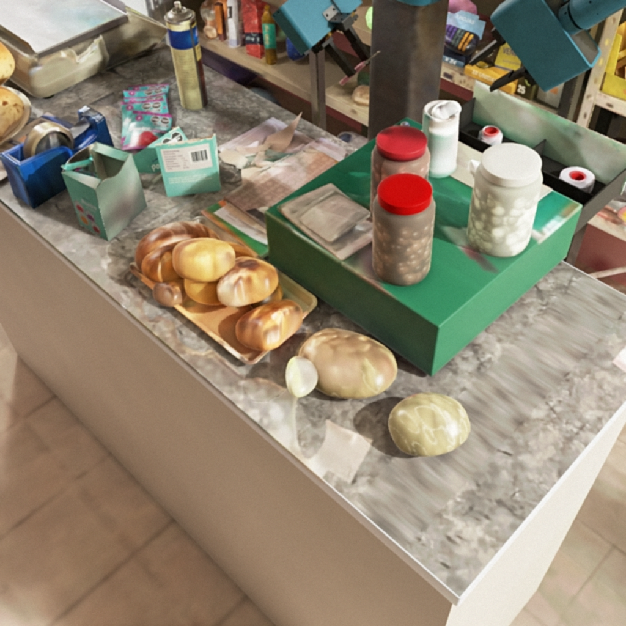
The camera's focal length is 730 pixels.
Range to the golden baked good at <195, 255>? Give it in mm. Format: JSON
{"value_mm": 1157}

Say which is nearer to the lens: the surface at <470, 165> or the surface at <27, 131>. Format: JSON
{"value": "surface at <470, 165>"}

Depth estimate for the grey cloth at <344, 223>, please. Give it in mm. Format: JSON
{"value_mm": 1143}

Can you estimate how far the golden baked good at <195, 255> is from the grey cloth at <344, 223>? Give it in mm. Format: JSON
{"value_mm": 241}

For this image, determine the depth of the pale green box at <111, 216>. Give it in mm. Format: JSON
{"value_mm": 1312}

